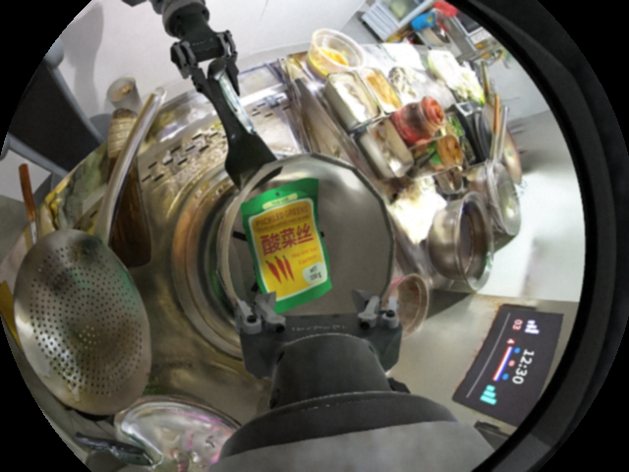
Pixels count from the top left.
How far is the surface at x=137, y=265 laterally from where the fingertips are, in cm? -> left 29.7 cm
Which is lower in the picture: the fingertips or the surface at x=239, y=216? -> the fingertips
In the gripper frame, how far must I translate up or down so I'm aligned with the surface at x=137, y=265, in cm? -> up 0.3 cm
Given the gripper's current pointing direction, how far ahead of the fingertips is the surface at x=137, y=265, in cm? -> 8.0 cm
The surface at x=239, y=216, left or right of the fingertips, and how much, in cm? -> left 12.2 cm
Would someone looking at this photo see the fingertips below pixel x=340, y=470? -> no
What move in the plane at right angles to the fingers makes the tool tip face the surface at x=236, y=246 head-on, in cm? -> left 12.7 cm; up 3.2 cm
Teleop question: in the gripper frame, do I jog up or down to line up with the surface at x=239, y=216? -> up
